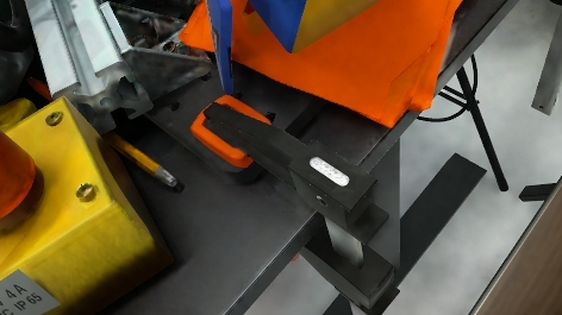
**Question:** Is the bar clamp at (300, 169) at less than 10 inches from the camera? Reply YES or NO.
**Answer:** YES.

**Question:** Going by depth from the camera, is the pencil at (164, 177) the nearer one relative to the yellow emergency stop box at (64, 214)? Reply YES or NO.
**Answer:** NO.

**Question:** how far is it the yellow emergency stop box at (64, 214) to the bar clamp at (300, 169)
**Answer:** 3.7 inches.

